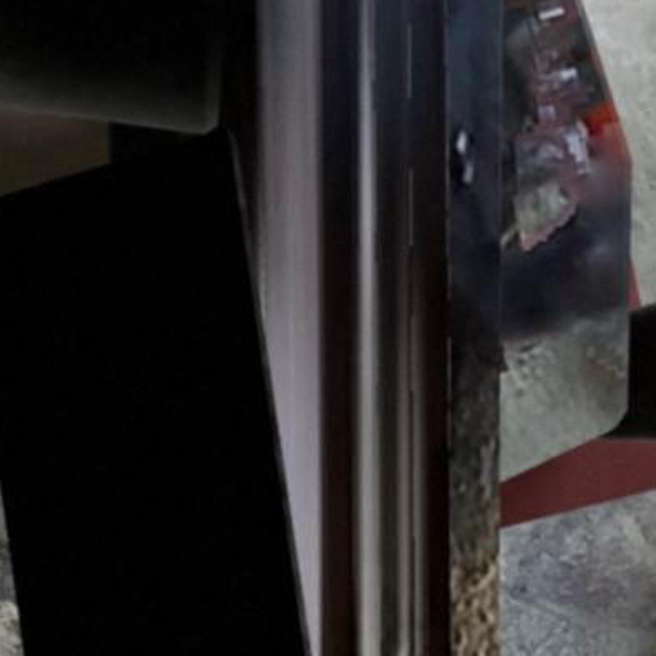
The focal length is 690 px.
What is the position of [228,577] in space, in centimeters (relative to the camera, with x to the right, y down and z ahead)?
(-1.4, 3.5, 9.1)

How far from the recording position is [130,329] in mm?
99

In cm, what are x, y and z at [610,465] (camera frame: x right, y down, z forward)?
(50.3, 25.2, 125.4)

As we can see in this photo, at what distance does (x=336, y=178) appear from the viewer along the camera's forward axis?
0.425ft

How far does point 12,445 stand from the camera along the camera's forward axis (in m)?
0.100

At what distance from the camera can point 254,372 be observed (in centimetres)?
9.4

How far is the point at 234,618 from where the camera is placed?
0.294 ft

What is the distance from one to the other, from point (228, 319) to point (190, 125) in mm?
26

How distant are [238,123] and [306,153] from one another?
0.66 inches

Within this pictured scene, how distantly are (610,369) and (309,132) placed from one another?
0.124 meters

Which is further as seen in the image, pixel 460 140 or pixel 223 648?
pixel 460 140

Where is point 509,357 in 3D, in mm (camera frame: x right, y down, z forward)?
(50, 9, 198)

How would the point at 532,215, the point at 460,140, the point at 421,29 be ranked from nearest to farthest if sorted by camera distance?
the point at 421,29 < the point at 460,140 < the point at 532,215

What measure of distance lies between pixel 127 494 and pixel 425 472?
57mm

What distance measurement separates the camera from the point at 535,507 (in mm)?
1217

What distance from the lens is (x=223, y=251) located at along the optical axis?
97mm

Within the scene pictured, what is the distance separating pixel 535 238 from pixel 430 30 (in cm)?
8.5

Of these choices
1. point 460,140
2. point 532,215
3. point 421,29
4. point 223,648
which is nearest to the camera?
point 223,648

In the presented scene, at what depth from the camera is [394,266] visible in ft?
0.418

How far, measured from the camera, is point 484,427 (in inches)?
6.99

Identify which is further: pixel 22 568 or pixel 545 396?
pixel 545 396

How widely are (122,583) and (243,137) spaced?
0.068 m

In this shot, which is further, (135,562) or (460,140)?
(460,140)
